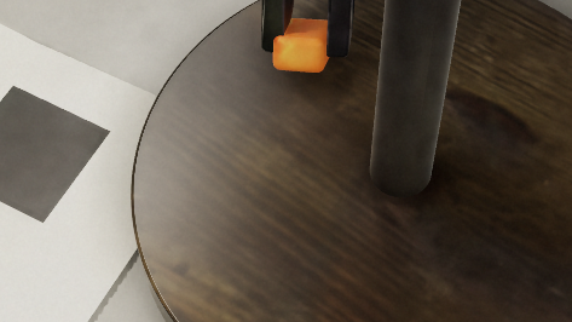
the small orange toy at x=308, y=49 distance to camera = 39 cm
the surface at x=21, y=321 distance to camera = 38 cm
the surface at x=133, y=65 distance to camera = 44 cm
the surface at x=105, y=234 distance to camera = 40 cm
the surface at x=102, y=21 distance to camera = 45 cm
